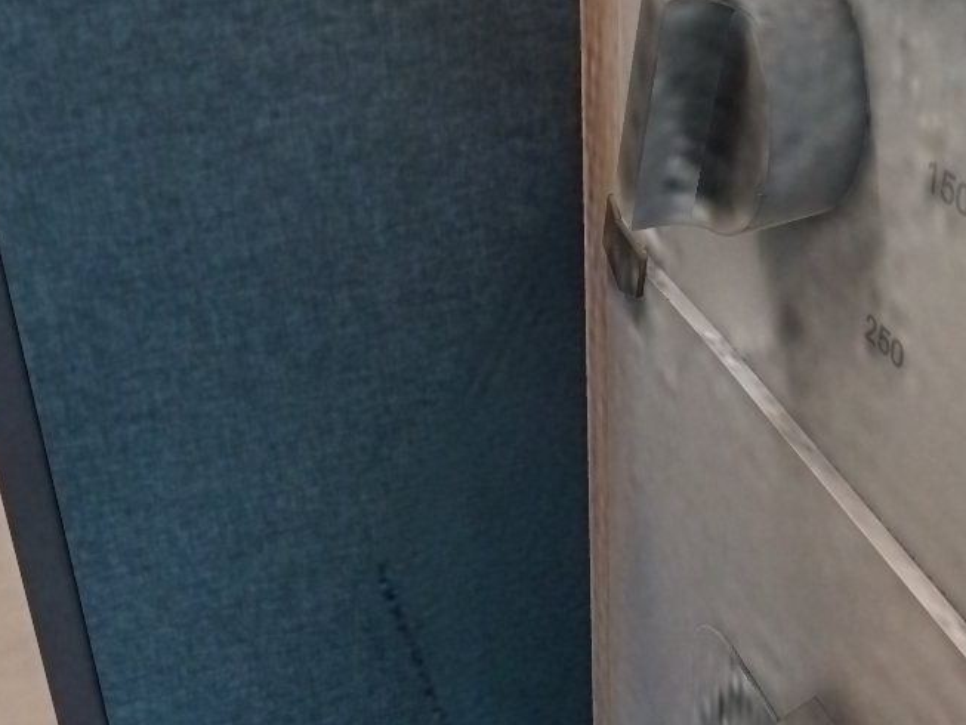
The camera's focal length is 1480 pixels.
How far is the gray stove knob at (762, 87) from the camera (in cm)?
18.9
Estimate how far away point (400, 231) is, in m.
0.471
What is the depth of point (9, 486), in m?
0.487
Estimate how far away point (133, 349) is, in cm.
47.5
